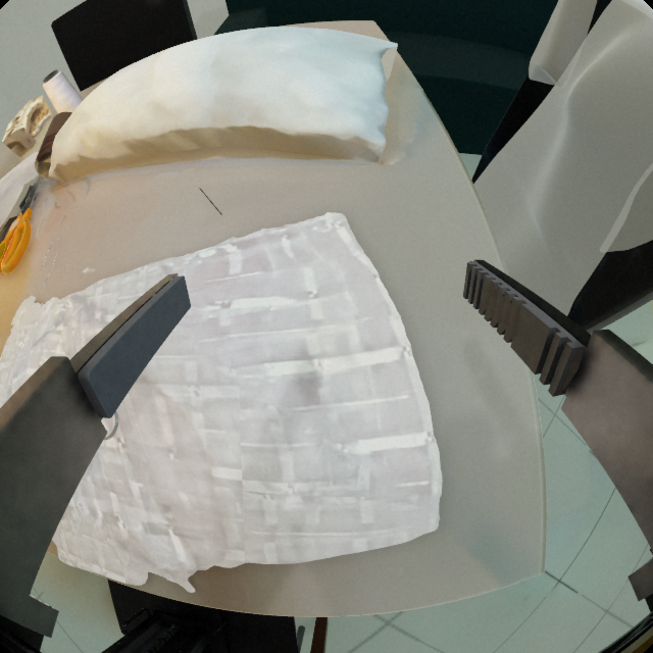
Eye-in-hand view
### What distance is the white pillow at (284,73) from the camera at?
18.5 cm

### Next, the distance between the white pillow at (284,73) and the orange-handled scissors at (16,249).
34.6 cm

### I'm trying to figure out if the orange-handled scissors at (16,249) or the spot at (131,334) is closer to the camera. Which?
The spot at (131,334)

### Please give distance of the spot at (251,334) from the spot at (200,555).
14.4 cm

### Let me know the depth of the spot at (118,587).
47.5 cm

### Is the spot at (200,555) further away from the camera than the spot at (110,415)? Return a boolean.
True

